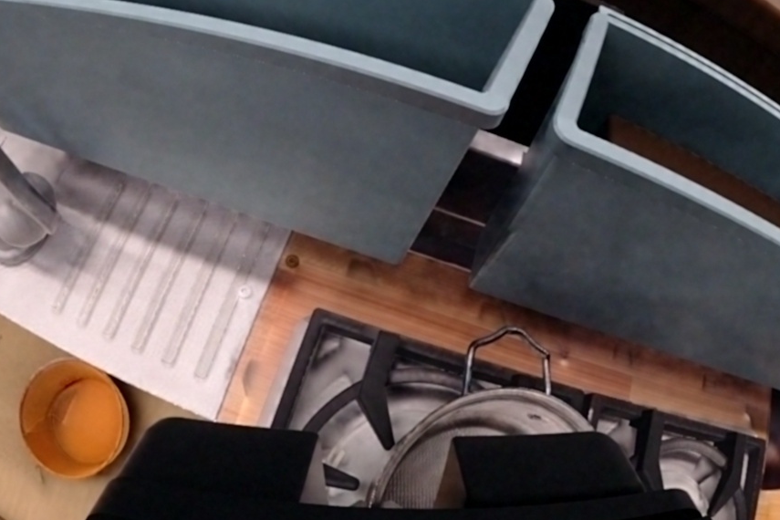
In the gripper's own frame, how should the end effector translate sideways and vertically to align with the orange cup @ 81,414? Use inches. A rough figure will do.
left 8 / down 3
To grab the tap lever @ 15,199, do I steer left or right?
left
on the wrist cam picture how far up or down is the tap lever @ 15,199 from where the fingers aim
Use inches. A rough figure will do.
up 4
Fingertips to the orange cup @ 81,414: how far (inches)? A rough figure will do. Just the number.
10
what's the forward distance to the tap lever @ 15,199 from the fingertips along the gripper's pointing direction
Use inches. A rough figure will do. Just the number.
2
